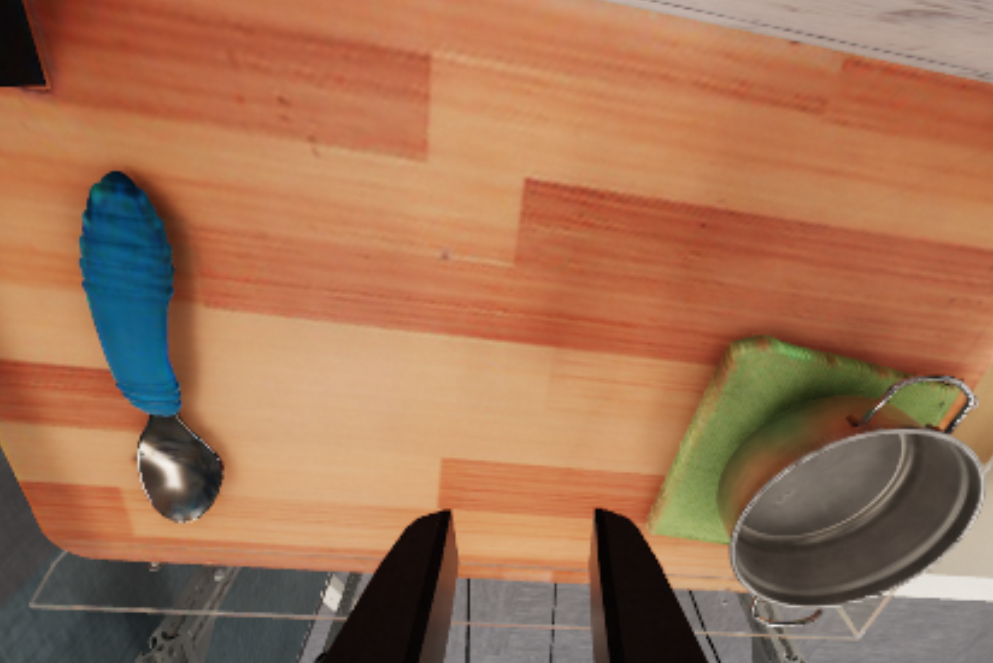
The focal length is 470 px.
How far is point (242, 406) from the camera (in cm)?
18.8
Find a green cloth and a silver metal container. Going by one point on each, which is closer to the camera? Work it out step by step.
Green cloth: pixel (745, 391), depth ≈ 18.8 cm
Silver metal container: pixel (803, 529), depth ≈ 22.7 cm
Comparison: 18.8 < 22.7
Answer: green cloth
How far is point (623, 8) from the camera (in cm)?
13.4
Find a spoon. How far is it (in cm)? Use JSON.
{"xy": [133, 285], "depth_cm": 14.8}
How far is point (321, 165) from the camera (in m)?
0.15
